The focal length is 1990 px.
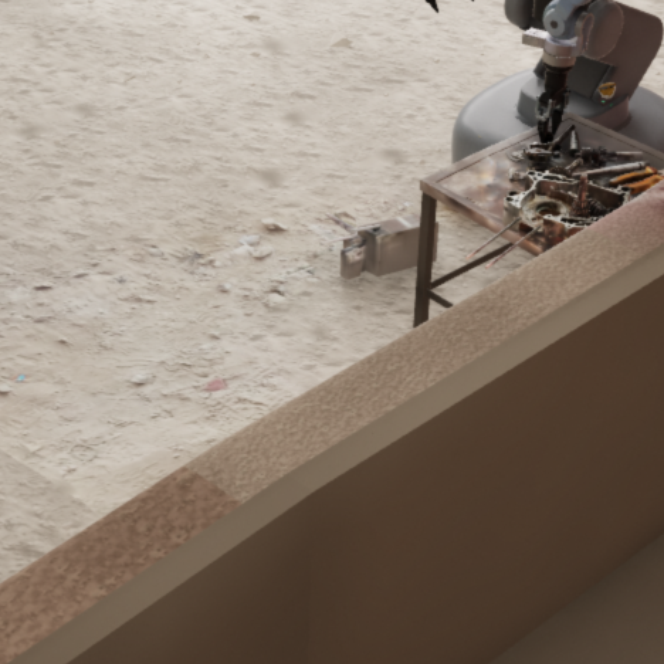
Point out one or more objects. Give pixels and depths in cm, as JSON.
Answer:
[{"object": "boxy metal assembly", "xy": [373, 239], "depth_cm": 480.4}, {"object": "silver crankcase", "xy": [548, 187], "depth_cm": 430.3}]

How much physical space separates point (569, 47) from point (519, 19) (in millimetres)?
465

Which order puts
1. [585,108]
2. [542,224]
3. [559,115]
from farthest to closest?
[585,108] > [559,115] > [542,224]

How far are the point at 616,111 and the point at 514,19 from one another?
36.3 centimetres

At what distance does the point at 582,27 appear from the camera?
433.3 centimetres

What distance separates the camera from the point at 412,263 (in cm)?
488.9

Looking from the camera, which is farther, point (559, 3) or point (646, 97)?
point (646, 97)

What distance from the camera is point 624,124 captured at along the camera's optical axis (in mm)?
4999

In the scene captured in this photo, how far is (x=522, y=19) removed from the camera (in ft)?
15.826

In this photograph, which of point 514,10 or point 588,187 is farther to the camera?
point 514,10

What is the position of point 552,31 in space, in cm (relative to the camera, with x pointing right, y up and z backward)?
(48.5, 65.9, -435.6)

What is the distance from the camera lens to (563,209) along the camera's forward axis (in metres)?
4.242

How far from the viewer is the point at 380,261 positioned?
4.837 metres

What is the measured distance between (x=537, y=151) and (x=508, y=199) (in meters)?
0.263

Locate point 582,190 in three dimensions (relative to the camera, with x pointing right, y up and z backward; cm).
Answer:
(52.5, 29.6, -416.3)

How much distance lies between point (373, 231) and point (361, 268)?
0.112m

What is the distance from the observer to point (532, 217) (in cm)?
422.2

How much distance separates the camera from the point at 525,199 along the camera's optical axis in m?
4.249
